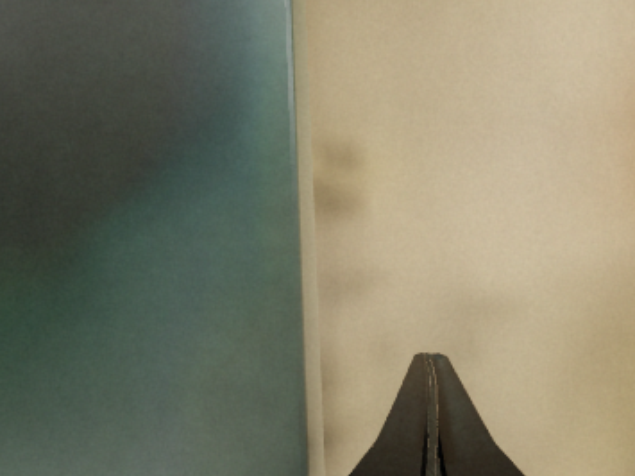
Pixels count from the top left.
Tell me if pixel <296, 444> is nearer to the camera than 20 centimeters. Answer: yes
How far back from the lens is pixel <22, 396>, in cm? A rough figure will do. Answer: 8 centimeters, roughly.
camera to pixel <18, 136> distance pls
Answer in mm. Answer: Depth: 86 millimeters.
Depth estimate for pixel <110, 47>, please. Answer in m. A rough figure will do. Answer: 0.09 meters or so.
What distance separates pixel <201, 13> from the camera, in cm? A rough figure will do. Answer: The depth is 9 centimeters.
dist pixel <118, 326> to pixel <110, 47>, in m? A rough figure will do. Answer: About 0.05 meters, straight-line.
